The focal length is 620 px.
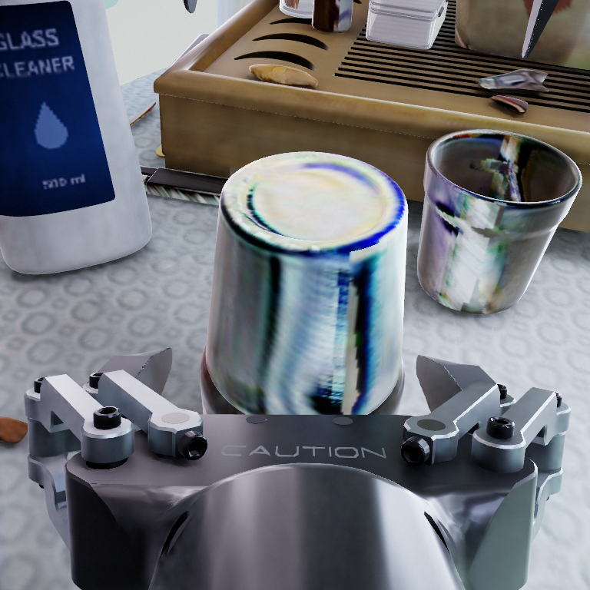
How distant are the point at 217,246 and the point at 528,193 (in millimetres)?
205

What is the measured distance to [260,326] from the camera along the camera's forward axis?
176 millimetres

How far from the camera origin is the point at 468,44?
432 mm

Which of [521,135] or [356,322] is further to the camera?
[521,135]

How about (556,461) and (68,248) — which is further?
(68,248)

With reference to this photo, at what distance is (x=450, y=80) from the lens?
39.1 centimetres

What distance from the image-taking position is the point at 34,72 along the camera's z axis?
0.846ft

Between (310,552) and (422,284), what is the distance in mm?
269

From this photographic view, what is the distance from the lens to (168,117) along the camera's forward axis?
38.0cm

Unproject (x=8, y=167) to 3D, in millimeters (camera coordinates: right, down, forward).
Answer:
(-131, -58, 281)

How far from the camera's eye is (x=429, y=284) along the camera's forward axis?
0.322 m

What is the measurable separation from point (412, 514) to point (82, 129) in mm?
248

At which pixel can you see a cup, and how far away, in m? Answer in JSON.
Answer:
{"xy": [504, 226], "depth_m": 0.273}

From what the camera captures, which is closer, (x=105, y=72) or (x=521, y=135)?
(x=105, y=72)

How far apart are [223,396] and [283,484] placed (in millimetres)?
117

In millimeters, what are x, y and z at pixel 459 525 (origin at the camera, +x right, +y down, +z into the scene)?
(28, 40, 106)

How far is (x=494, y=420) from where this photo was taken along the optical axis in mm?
122

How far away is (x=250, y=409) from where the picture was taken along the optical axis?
196 mm
